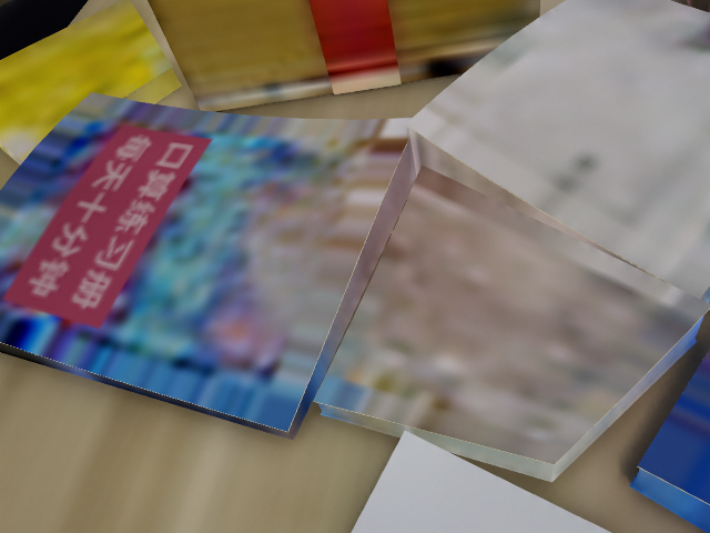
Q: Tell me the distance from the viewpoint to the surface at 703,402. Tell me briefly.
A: That's 21.0 cm.
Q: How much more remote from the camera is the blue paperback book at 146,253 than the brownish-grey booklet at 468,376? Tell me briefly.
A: I'd say 6.6 cm.
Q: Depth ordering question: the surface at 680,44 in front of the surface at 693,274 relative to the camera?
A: no
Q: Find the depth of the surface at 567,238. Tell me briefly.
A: 25.7 cm.
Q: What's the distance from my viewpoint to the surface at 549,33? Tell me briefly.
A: The camera is 32.2 cm from the surface at 549,33.
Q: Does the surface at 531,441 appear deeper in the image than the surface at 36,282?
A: no
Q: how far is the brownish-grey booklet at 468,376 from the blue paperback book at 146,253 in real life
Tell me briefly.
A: 16.0 cm or so.
